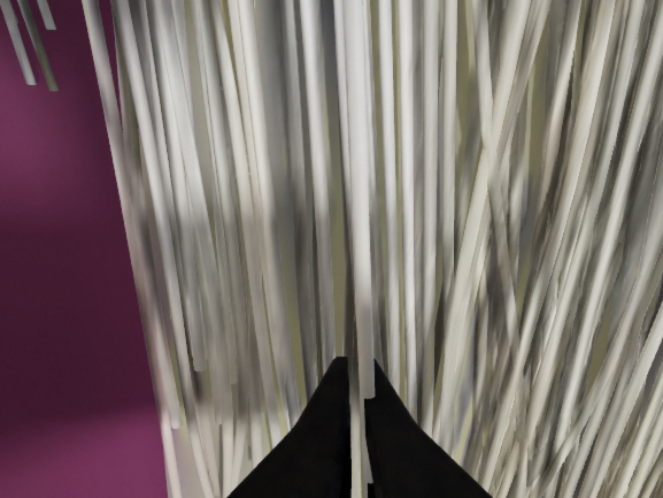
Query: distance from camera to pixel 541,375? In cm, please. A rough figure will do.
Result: 13 cm
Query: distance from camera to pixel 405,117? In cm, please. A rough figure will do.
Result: 10 cm
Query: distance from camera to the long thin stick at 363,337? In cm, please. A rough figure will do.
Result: 8 cm
